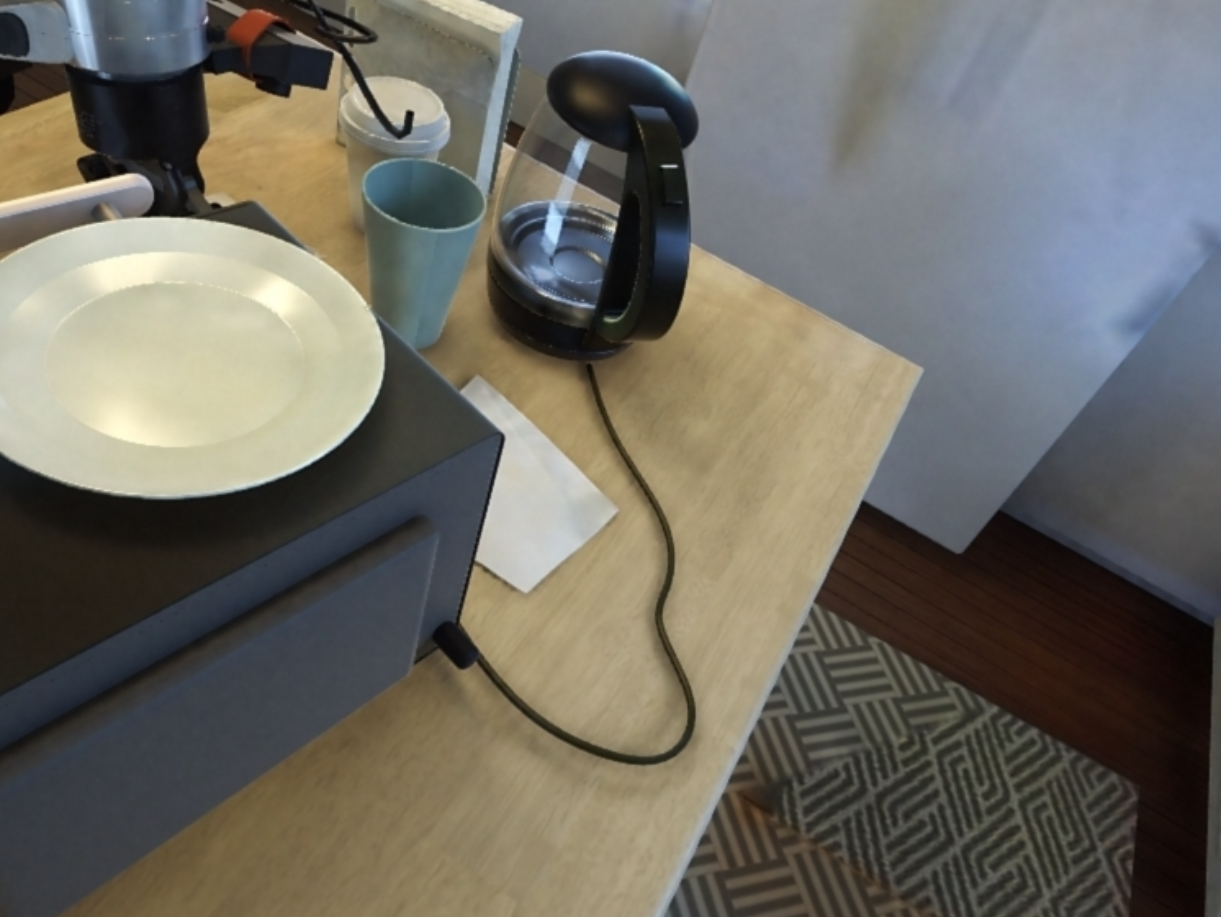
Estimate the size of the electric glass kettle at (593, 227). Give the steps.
Actual size ≈ 22.9 cm
Endpoints: (569, 350), (628, 55)
Size in pixels = √((628 - 569)² + (350 - 55)²) = 301 px
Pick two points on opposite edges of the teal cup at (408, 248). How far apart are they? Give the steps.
Actual size ≈ 7.7 cm
Endpoints: (365, 232), (464, 269)
Size in pixels = √((464 - 365)² + (269 - 232)²) = 106 px
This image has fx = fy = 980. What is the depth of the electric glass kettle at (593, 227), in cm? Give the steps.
Depth = focal length × actual size / size in pixels = 980 × 22.9 / 301 = 74.6 cm
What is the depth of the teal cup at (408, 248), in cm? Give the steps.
Depth = focal length × actual size / size in pixels = 980 × 7.7 / 106 = 71.2 cm
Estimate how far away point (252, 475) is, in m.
0.387
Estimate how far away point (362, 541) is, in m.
0.433
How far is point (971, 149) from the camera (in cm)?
154.2
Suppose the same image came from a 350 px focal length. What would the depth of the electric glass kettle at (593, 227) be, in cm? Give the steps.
Depth = focal length × actual size / size in pixels = 350 × 22.9 / 301 = 26.6 cm
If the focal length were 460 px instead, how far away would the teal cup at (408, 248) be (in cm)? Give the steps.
Depth = focal length × actual size / size in pixels = 460 × 7.7 / 106 = 33.4 cm
